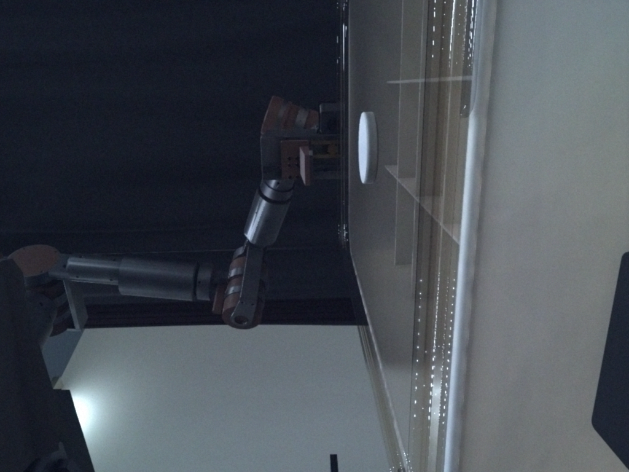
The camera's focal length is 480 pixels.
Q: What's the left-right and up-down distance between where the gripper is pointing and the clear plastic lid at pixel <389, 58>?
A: 2.9 cm to the right, 4.3 cm up
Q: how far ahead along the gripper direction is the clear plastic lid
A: 14.2 cm
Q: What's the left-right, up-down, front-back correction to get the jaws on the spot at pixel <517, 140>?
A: 3.9 cm to the right, 2.2 cm up, 4.0 cm forward
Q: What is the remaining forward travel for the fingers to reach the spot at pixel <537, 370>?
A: 4.1 cm
